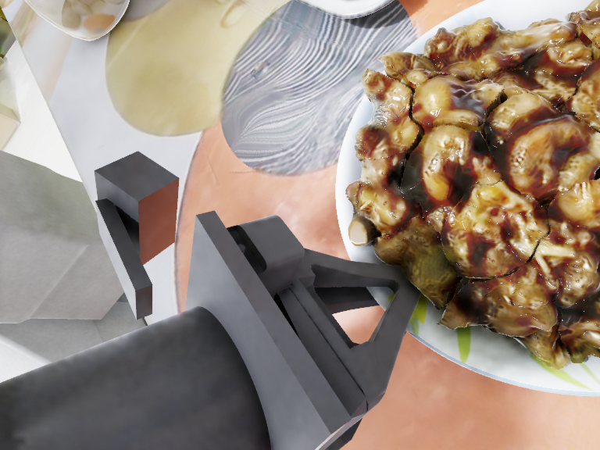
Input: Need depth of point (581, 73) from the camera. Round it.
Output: 0.15 meters
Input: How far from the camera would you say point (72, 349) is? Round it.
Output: 0.57 meters
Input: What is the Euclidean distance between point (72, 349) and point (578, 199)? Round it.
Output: 0.66 meters
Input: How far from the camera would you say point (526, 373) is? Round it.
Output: 0.14 meters
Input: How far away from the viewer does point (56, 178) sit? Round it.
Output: 0.56 meters
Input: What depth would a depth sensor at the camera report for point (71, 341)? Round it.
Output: 0.58 meters
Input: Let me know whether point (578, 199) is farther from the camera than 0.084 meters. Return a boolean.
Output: True
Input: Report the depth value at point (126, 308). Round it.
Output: 0.71 meters
